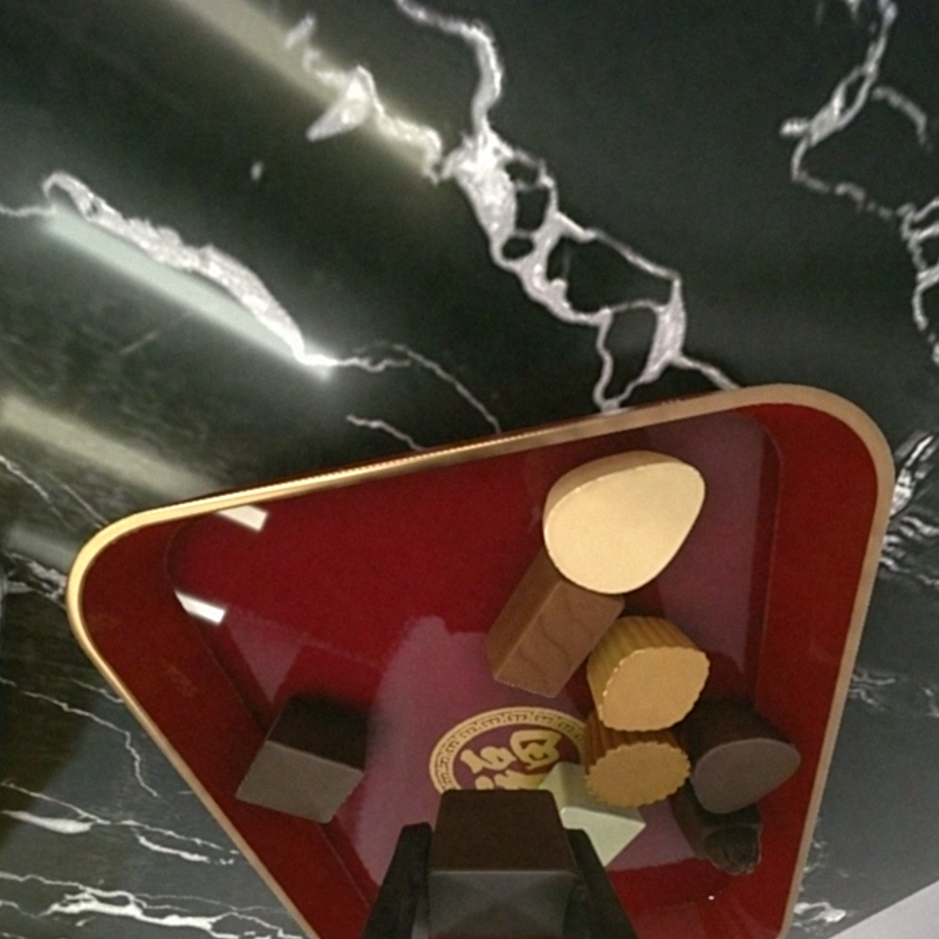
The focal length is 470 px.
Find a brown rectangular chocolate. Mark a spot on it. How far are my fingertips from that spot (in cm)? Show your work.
Where the fingertips would meet: pixel (497, 888), depth ≈ 9.8 cm
Brown rectangular chocolate: pixel (535, 612), depth ≈ 10.7 cm
Ahead = object depth - fingertip depth = 10.7 - 9.8 = 0.9 cm
Right of the fingertips ≈ 0.9 cm
Down from the fingertips ≈ -5.6 cm
Straight-line distance = √(ahead² + right² + down²) = √(0.9² + 0.9² + (-5.6)²) = 5.7 cm
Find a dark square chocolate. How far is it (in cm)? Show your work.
Pixel: (524, 872)
Edge pixels: (427, 865), (576, 865)
Size in the image = 576 - 427 = 149 px
Physical size ≈ 2.7 cm
Distance = focal length · physical size / size in the image = 470 · 2.7 / 149 = 8.5 cm
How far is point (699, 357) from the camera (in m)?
0.099
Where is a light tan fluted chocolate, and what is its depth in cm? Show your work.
Pixel: (654, 689)
Edge pixels: (587, 673), (707, 673)
Size in the image = 707 - 587 = 120 px
Physical size ≈ 2.9 cm
Distance = focal length · physical size / size in the image = 470 · 2.9 / 120 = 11.4 cm
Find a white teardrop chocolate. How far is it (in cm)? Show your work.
Pixel: (597, 512)
Edge pixels: (582, 585), (649, 451)
Size in the image = √((649 - 582)² + (585 - 451)²) = 150 px
Physical size ≈ 3.1 cm
Distance = focal length · physical size / size in the image = 470 · 3.1 / 150 = 9.7 cm
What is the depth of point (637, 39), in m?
0.076
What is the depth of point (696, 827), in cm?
15.3
